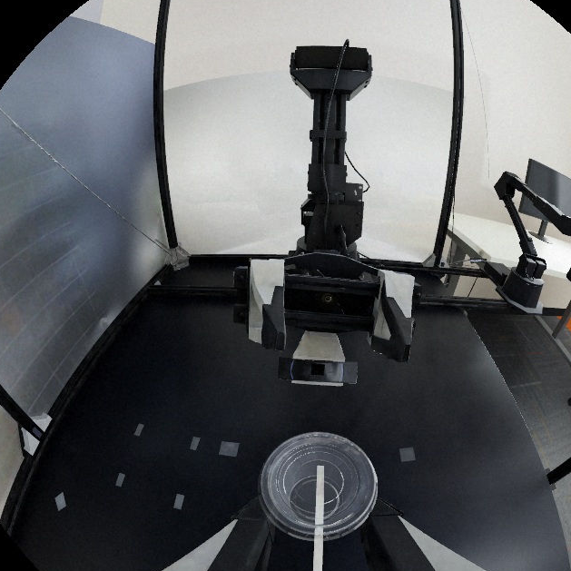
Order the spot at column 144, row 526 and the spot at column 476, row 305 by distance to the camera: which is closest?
the spot at column 144, row 526
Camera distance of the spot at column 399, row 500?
193 mm
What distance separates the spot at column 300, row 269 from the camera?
223 mm
